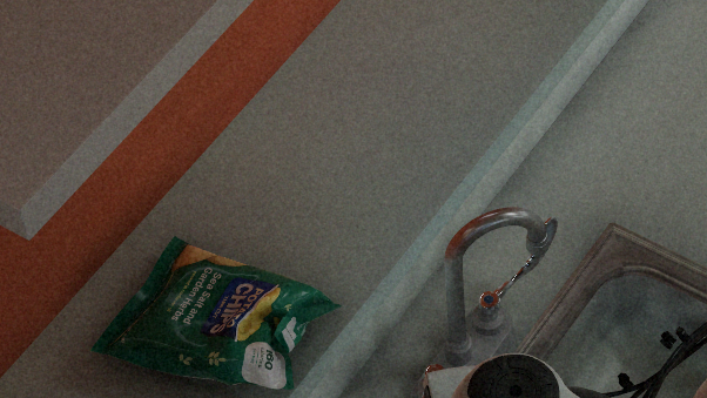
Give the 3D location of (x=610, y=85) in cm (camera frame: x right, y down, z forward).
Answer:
(29.0, -12.9, 240.5)

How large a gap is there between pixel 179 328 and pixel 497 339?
0.667 m

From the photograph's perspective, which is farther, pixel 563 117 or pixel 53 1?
pixel 563 117

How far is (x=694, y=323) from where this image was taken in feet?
7.427

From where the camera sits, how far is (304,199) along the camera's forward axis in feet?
5.566

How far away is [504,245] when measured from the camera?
7.480 feet

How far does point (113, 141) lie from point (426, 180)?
20.75 inches

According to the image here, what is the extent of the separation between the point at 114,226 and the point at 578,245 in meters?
0.742

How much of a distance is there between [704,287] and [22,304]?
2.885 ft

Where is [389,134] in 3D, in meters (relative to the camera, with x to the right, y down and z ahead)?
(0.029, -0.052, 1.730)

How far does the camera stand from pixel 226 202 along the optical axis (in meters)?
1.703

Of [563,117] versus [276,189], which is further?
[563,117]

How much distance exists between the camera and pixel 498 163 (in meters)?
2.284

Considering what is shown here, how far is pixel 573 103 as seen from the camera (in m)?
2.392

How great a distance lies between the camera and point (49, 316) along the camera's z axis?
164.2 centimetres

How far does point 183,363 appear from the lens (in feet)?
5.126

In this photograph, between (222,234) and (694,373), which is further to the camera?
(694,373)
